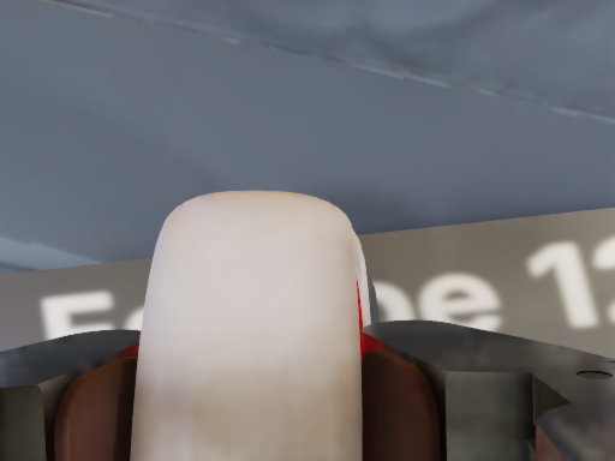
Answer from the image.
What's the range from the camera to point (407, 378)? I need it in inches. 4.9 inches
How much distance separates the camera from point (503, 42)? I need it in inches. 10.2 inches
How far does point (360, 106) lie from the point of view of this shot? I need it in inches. 10.1 inches
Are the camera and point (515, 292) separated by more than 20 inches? No
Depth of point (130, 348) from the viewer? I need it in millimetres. 145 millimetres
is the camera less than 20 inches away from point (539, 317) Yes
